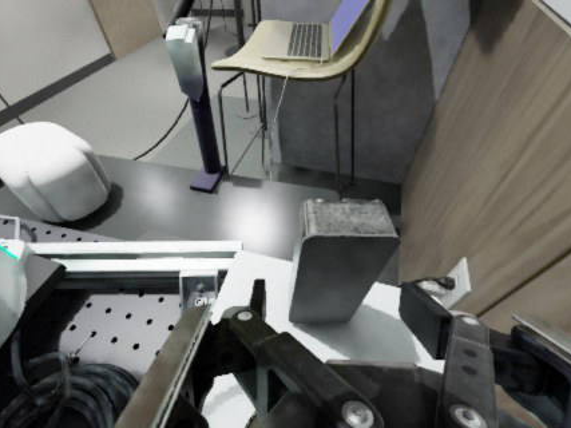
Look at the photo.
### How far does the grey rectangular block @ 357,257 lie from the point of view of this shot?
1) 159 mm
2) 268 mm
1

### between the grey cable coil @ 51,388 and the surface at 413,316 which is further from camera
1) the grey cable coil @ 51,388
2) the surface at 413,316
1

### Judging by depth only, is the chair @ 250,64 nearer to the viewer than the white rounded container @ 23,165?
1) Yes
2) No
2

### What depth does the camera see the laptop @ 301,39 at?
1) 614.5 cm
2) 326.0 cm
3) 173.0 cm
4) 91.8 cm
4

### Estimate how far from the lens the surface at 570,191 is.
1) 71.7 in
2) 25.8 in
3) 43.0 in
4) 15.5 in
4

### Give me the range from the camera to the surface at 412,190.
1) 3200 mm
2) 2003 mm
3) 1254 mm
3

